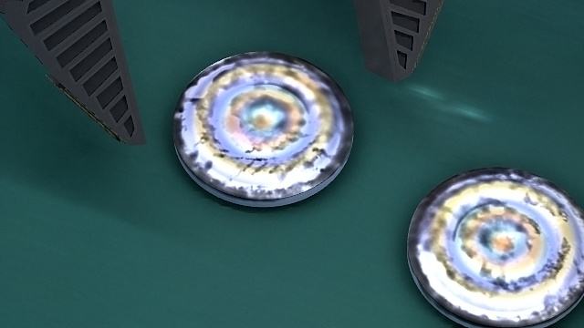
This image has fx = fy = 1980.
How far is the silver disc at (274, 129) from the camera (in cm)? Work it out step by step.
Real size: about 4.7 cm
Endpoints: (172, 129), (353, 129)
Size in the image = 353 - 172 = 181 px
Distance from the camera = focal length * real size / size in the image = 1980 * 4.7 / 181 = 51.4 cm
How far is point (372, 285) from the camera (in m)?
0.498
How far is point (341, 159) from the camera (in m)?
0.511
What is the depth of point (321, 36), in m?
0.541
